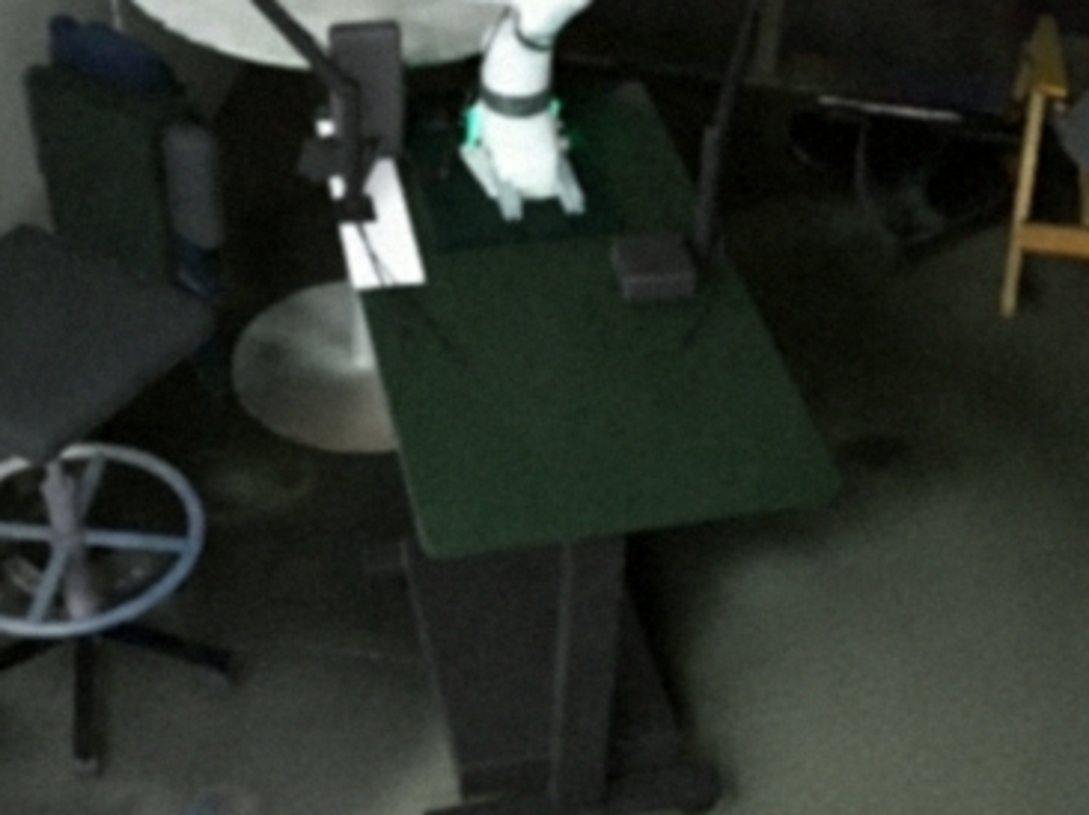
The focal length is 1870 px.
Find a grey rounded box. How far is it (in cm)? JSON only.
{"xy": [659, 272], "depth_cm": 291.1}
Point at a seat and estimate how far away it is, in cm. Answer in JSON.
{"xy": [49, 343], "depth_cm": 303.8}
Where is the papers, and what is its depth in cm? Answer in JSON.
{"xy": [385, 233], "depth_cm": 302.7}
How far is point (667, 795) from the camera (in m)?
3.354
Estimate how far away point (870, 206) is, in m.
4.875
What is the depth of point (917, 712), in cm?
368.8
